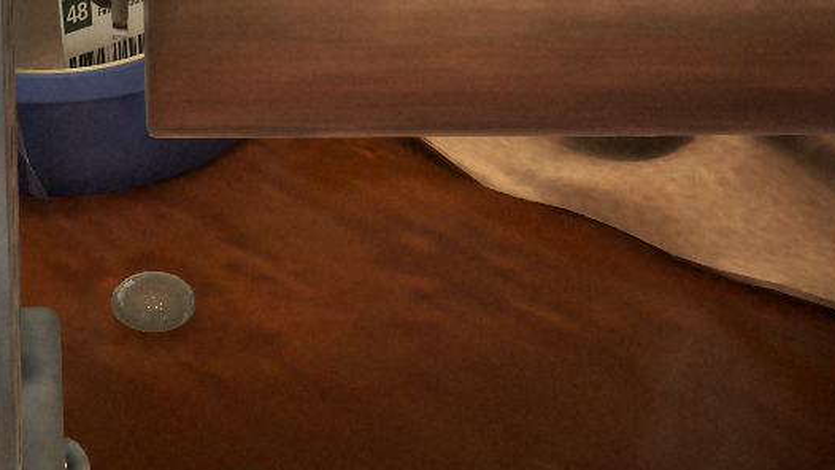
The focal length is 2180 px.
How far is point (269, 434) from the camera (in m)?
0.44
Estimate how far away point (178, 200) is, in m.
0.52
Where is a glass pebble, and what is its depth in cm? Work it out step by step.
Location: (177, 305)
Edges: (111, 301), (194, 301)
Size in pixels = 194 - 111 = 83 px
Real size ≈ 1.8 cm
Distance from the camera = focal length · real size / size in pixels = 2180 · 1.8 / 83 = 47.3 cm
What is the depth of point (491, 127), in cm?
25.9
